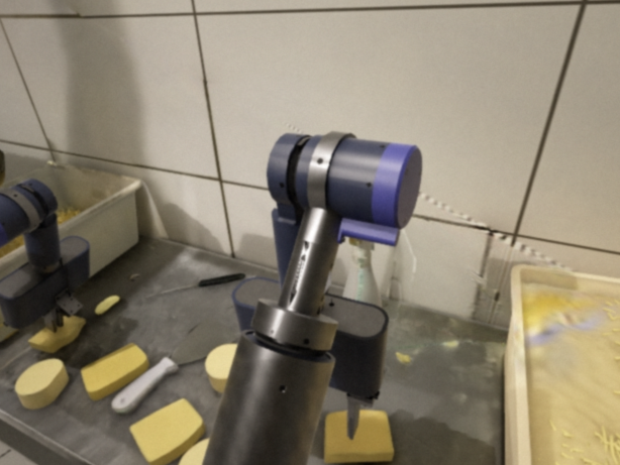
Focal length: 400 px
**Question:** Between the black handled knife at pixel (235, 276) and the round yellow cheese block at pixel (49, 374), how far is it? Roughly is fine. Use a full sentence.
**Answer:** In the real scene, the round yellow cheese block at pixel (49, 374) and the black handled knife at pixel (235, 276) are separated by 38 centimetres, point to point.

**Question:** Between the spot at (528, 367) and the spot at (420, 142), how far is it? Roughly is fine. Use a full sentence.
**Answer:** In the real scene, the spot at (420, 142) and the spot at (528, 367) are separated by 35 centimetres, point to point.

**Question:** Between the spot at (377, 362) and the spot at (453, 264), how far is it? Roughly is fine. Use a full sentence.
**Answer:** In the real scene, the spot at (453, 264) and the spot at (377, 362) are separated by 40 centimetres, point to point.

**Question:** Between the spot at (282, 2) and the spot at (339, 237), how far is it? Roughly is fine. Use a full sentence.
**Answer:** In the real scene, the spot at (339, 237) and the spot at (282, 2) are separated by 49 centimetres, point to point.

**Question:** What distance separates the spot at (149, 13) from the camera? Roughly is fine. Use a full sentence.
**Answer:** Along the camera's viewing axis, the spot at (149, 13) is 73 centimetres out.

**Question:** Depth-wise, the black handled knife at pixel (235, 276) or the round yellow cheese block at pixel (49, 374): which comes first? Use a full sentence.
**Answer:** Looking at the black handled knife at pixel (235, 276) and the round yellow cheese block at pixel (49, 374), what sits nearer the lens is the round yellow cheese block.

